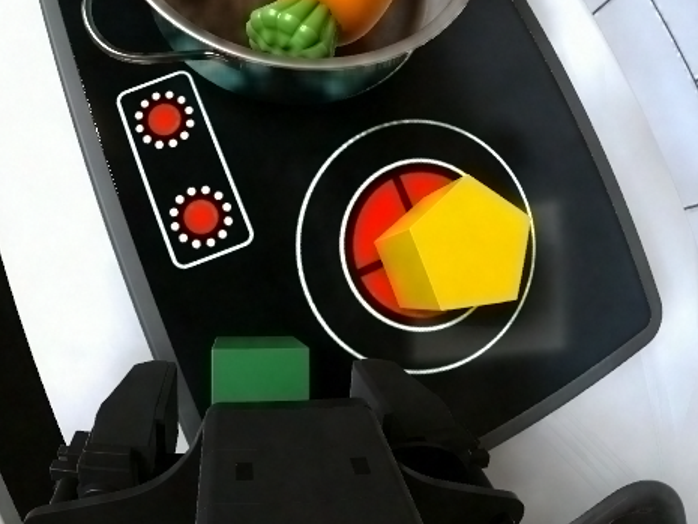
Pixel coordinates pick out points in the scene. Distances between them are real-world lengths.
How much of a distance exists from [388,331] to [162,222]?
0.279ft

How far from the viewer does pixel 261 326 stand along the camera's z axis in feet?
0.601

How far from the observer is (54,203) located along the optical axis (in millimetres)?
174

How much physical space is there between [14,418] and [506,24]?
75.9 cm

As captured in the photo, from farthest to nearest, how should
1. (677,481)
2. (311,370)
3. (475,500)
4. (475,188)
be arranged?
(677,481)
(311,370)
(475,188)
(475,500)

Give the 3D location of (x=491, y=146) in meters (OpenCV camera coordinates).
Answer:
(0.055, -0.041, 0.204)

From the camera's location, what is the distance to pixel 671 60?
0.197 meters

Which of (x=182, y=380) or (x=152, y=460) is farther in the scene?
(x=182, y=380)

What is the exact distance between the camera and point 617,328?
21.2 cm

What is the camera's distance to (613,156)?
0.221 m

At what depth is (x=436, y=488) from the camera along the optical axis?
0.103 meters

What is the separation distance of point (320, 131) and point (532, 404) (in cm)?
13.0

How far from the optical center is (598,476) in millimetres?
212

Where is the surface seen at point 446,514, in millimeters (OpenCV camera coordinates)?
(21, 52, 106)

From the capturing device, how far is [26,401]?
662 millimetres

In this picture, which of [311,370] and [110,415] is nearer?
[110,415]

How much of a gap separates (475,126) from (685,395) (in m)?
0.160

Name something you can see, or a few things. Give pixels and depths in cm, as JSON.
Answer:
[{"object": "yellow block", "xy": [454, 266], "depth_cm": 15.6}]
